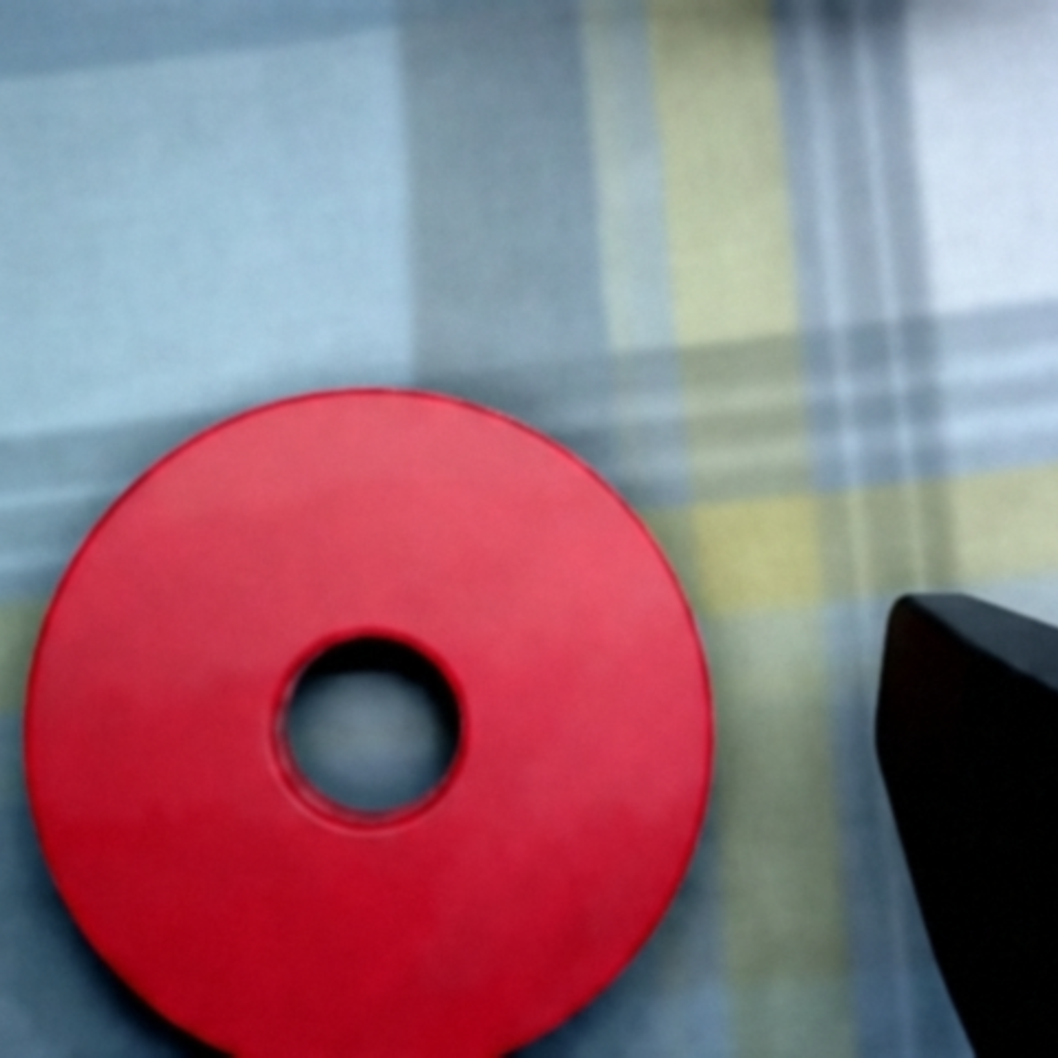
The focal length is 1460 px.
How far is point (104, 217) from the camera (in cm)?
10.3
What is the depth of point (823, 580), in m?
0.101
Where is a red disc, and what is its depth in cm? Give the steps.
Location: (512, 571)
Opposite edges: (24, 722), (713, 722)
Apparent size = 713 - 24 = 689 px
Real size ≈ 4.4 cm
Distance = focal length × real size / apparent size = 1460 × 4.4 / 689 = 9.3 cm
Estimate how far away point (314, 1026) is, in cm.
9.1
